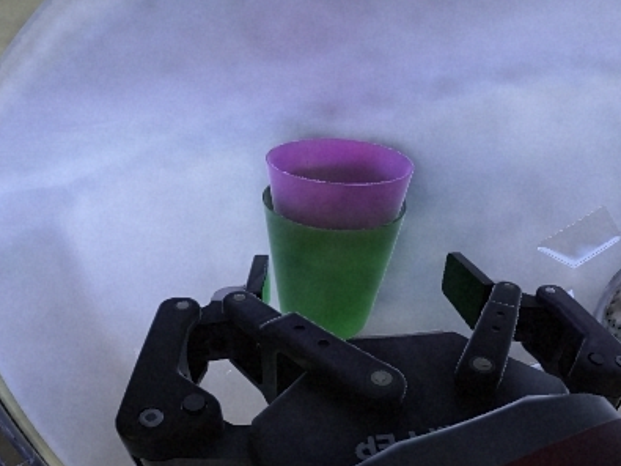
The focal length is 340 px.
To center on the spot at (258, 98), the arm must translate left.
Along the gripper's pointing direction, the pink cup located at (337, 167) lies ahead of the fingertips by 0.06 meters.
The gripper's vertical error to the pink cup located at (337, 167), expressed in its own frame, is 0.04 meters up.
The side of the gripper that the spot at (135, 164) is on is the left.
